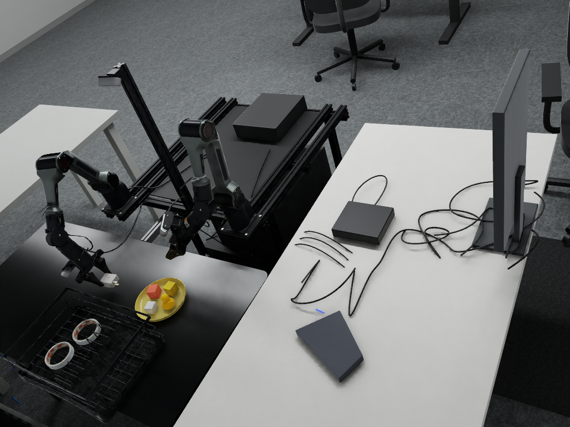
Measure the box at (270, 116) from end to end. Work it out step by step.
Real size ≈ 26.1 cm
Endpoints: (240, 115), (298, 118)
Apparent size = √((298 - 240)² + (118 - 115)²) = 58 px
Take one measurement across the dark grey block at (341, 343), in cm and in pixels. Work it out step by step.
Real size ≈ 10.8 cm
Endpoints: (317, 356), (354, 337)
Apparent size = √((354 - 317)² + (356 - 337)²) = 42 px
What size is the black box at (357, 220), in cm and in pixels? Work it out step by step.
Real size ≈ 16.4 cm
Endpoints: (338, 217), (388, 227)
Apparent size = √((388 - 338)² + (227 - 217)²) = 51 px
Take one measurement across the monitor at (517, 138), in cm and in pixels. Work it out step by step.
Real size ≈ 47.4 cm
Endpoints: (501, 252), (529, 61)
Apparent size = √((529 - 501)² + (252 - 61)²) = 193 px
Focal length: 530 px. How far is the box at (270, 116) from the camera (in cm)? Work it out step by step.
Distance = focal length × real size / apparent size = 530 × 26.1 / 58 = 238.5 cm
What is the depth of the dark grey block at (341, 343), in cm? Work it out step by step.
Distance = focal length × real size / apparent size = 530 × 10.8 / 42 = 136.3 cm
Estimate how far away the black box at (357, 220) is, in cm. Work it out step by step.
Distance = focal length × real size / apparent size = 530 × 16.4 / 51 = 170.4 cm
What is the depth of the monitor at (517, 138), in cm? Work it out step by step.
Distance = focal length × real size / apparent size = 530 × 47.4 / 193 = 130.2 cm
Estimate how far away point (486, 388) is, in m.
1.216
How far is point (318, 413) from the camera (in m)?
1.278
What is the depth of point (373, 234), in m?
1.618
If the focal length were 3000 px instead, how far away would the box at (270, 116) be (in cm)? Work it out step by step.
Distance = focal length × real size / apparent size = 3000 × 26.1 / 58 = 1350.0 cm
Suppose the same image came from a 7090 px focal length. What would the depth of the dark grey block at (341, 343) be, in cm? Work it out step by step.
Distance = focal length × real size / apparent size = 7090 × 10.8 / 42 = 1823.1 cm
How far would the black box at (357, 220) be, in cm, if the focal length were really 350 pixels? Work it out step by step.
Distance = focal length × real size / apparent size = 350 × 16.4 / 51 = 112.5 cm
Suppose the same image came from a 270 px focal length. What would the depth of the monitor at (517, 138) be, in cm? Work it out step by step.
Distance = focal length × real size / apparent size = 270 × 47.4 / 193 = 66.3 cm
